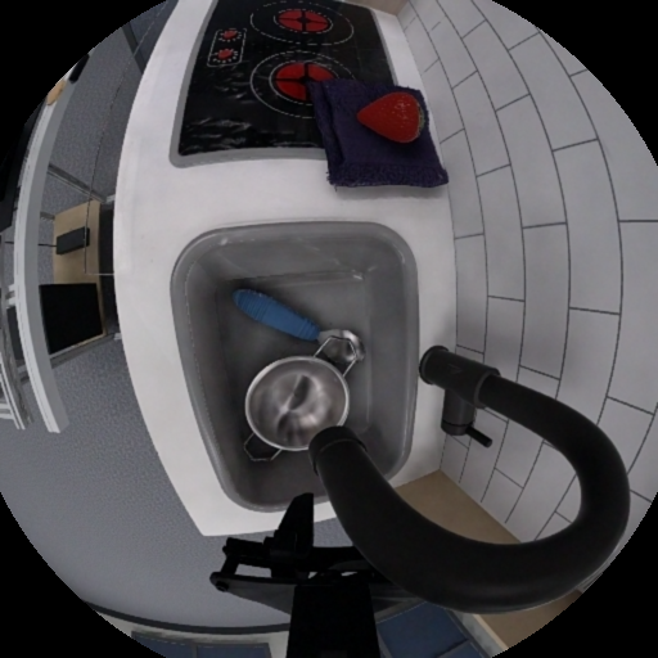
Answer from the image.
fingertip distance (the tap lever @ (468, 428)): 5 in
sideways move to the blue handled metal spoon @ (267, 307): Left by 2 in
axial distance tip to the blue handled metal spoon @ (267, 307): 4 in
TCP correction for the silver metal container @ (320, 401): Left by 0 in, up by 1 in
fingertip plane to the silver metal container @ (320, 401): 5 in
